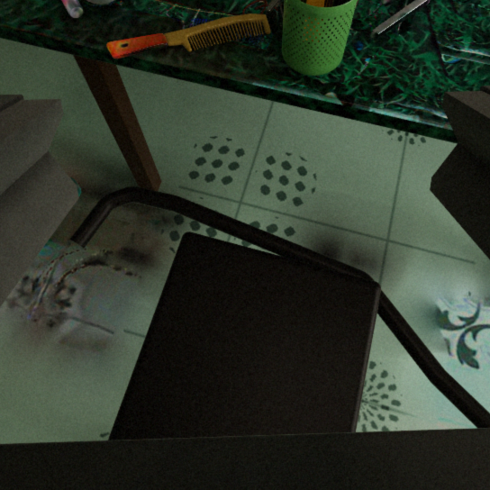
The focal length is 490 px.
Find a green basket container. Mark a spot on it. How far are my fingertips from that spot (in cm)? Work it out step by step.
Where the fingertips would meet: at (253, 130), depth ≈ 11.1 cm
Green basket container: at (305, 63), depth ≈ 55.8 cm
Forward = object depth − fingertip depth = 55.8 − 11.1 = 44.7 cm
Right of the fingertips ≈ 5.6 cm
Down from the fingertips ≈ -14.1 cm
Straight-line distance = √(forward² + right² + down²) = √(44.7² + 5.6² + (-14.1)²) = 47.2 cm
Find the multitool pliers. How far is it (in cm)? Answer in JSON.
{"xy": [401, 15], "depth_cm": 60.3}
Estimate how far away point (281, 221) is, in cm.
130.1
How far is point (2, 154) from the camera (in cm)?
7.2
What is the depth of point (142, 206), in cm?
131.7
